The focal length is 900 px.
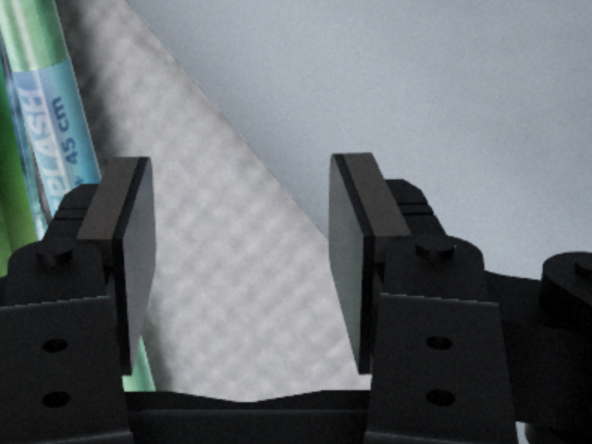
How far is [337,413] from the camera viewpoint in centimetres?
8.9

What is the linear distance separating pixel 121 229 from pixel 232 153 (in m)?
0.189

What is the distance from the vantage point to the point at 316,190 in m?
0.293

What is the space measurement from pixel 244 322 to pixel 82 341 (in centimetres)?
25.5

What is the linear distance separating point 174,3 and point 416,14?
0.077m

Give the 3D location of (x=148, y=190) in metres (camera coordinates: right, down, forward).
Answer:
(-0.025, -0.005, 0.153)

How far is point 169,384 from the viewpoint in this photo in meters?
0.367

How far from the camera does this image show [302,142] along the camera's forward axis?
287 mm

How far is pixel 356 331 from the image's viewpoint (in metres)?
0.135

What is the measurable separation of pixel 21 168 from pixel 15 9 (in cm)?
8.0

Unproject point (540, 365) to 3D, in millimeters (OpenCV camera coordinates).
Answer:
(29, 17, 115)

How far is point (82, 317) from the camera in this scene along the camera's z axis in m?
0.092

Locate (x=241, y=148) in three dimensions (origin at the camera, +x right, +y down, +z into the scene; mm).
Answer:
(-19, -25, 312)

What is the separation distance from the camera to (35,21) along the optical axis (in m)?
0.284

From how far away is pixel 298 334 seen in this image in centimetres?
33.6

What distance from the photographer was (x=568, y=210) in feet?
0.881
